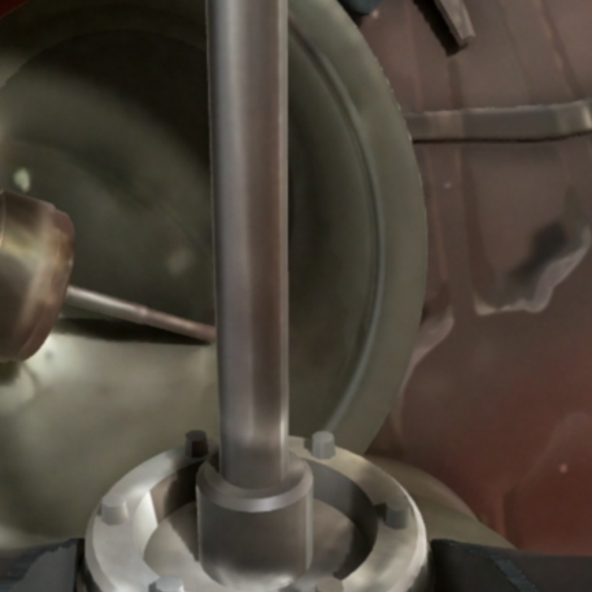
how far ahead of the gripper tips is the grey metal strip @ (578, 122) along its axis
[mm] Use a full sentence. The approach depth from the fingertips to the grey metal strip @ (578, 122) is about 148 mm.
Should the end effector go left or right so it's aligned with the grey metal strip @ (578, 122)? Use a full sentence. With respect to the fingers, the grey metal strip @ (578, 122) is located on the right.
